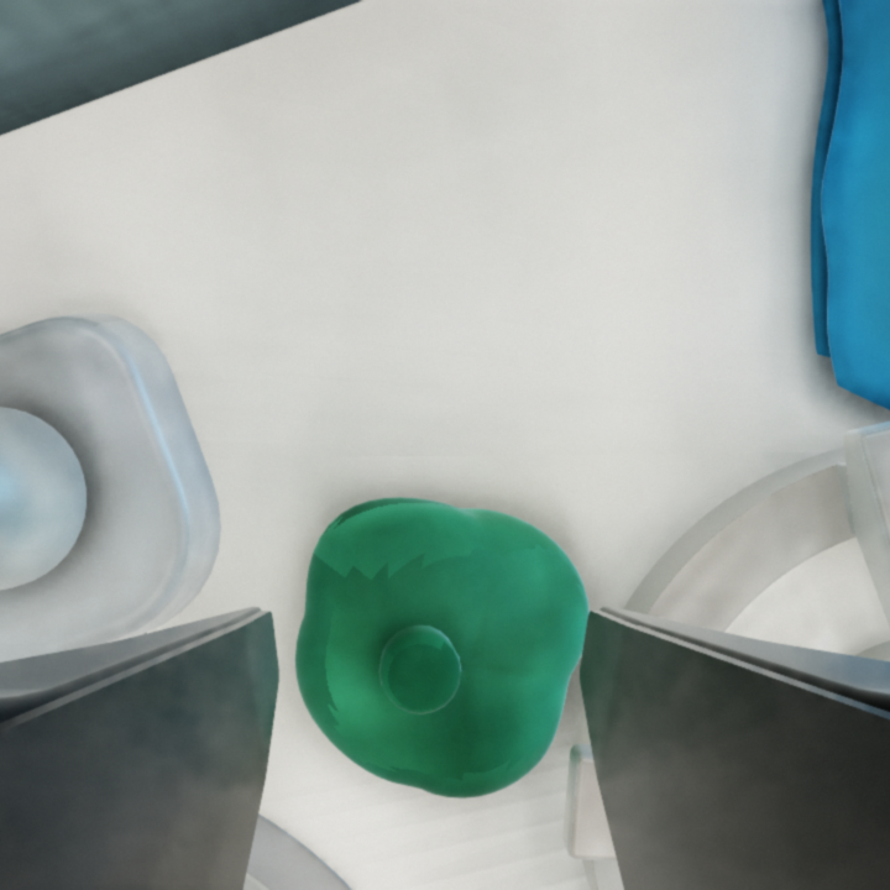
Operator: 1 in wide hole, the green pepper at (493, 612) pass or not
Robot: no
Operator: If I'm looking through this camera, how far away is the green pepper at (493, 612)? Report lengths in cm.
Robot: 15.3
